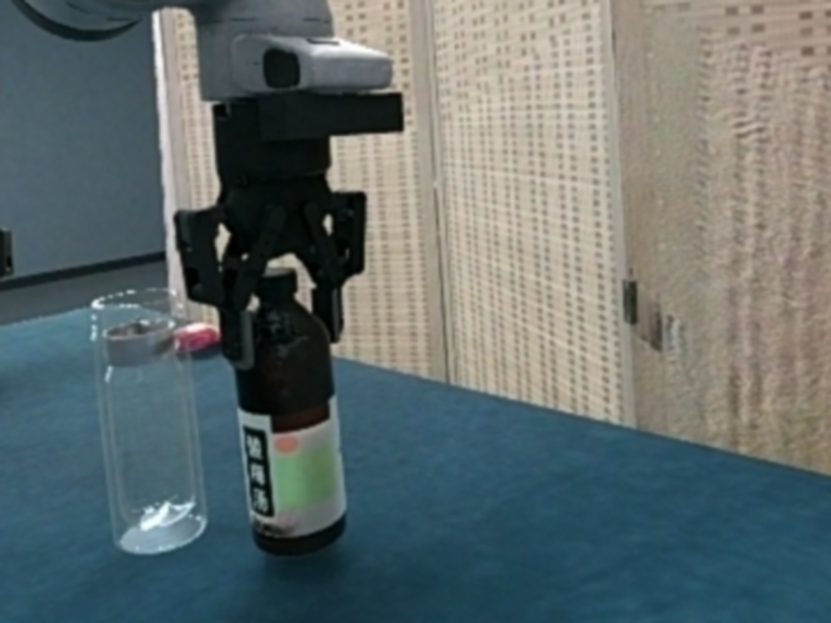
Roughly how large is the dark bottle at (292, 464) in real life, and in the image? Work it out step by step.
Physical size: about 16.9 cm
Edges: (276, 297), (301, 555)
Size in pixels = sqrt((301 - 276)^2 + (555 - 297)^2) = 259 px
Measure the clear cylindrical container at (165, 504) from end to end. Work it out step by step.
Physical size: about 19.0 cm
Edges: (134, 291), (163, 550)
Size in pixels = sqrt((163 - 134)^2 + (550 - 291)^2) = 261 px
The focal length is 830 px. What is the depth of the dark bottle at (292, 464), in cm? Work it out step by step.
Distance = focal length * physical size / size in pixels = 830 * 16.9 / 259 = 54.2 cm
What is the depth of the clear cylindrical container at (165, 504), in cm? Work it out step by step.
Distance = focal length * physical size / size in pixels = 830 * 19.0 / 261 = 60.4 cm
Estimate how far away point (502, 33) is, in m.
0.985
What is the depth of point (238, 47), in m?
0.490
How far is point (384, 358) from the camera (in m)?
1.313
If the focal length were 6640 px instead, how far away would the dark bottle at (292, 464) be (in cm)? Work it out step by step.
Distance = focal length * physical size / size in pixels = 6640 * 16.9 / 259 = 433.3 cm
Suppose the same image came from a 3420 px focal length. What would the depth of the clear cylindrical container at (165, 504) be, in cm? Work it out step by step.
Distance = focal length * physical size / size in pixels = 3420 * 19.0 / 261 = 249.0 cm
